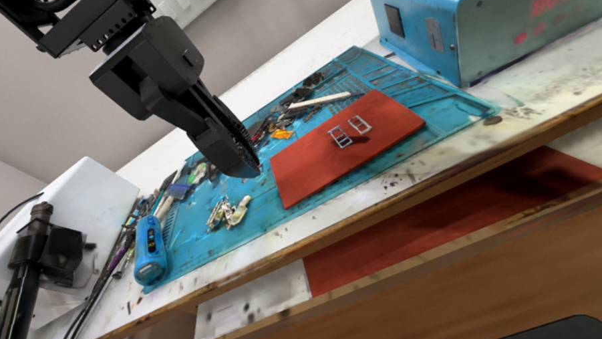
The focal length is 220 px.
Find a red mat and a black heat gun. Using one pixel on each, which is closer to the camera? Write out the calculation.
Red mat: at (320, 153), depth ≈ 27.9 cm
Black heat gun: at (17, 333), depth ≈ 24.9 cm
Depths: 24.9 < 27.9
Closer to the camera: black heat gun
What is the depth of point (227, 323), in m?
0.258
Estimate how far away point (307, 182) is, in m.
0.259
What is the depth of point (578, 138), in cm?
19.2
